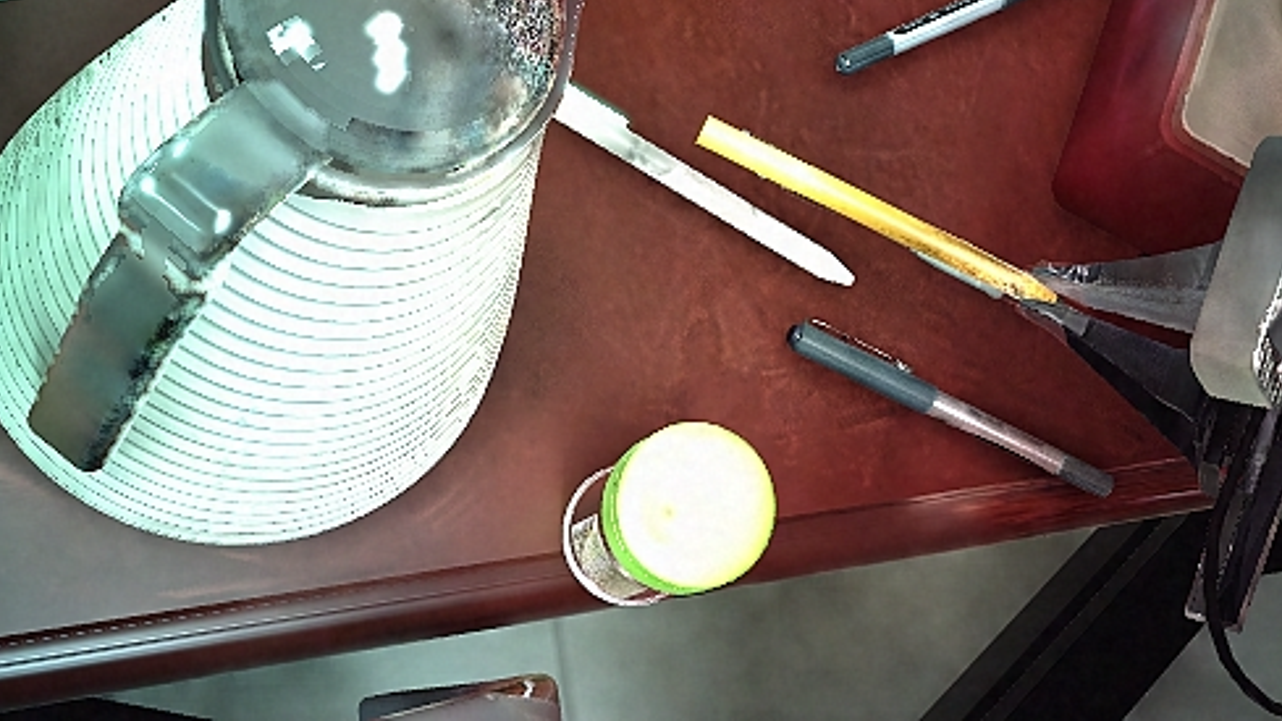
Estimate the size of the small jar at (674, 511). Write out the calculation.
Physical span: about 5.2 cm
Opposite edges: (605, 535), (770, 480)
Span in pixels = sqrt((770 - 605)^2 + (535 - 480)^2) = 174 px
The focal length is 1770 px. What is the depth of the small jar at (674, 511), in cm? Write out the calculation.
Depth = focal length * physical span / span in pixels = 1770 * 5.2 / 174 = 52.9 cm
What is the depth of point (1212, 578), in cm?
49.7
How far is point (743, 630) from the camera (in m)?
1.325
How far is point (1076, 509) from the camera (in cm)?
66.6
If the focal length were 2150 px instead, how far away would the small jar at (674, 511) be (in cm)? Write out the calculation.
Depth = focal length * physical span / span in pixels = 2150 * 5.2 / 174 = 64.3 cm
